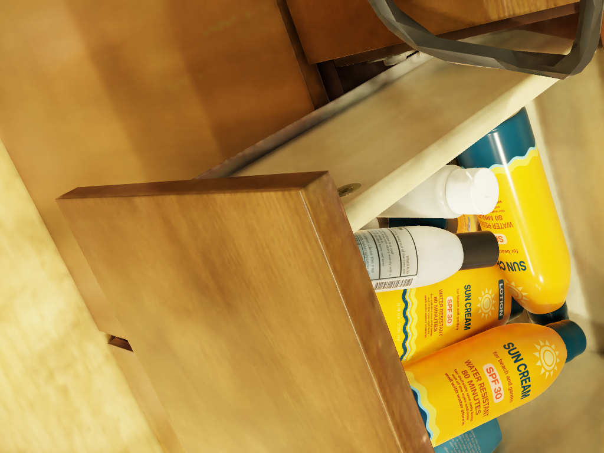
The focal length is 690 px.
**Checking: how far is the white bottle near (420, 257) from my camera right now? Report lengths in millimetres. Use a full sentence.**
By my estimate, the white bottle near (420, 257) is 436 millimetres from the camera.

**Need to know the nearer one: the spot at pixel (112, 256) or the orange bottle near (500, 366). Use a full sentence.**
Between the spot at pixel (112, 256) and the orange bottle near (500, 366), the lens is nearest to the spot at pixel (112, 256).

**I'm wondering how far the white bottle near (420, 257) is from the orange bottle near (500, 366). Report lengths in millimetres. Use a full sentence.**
The distance from the orange bottle near (500, 366) to the white bottle near (420, 257) is 111 millimetres.

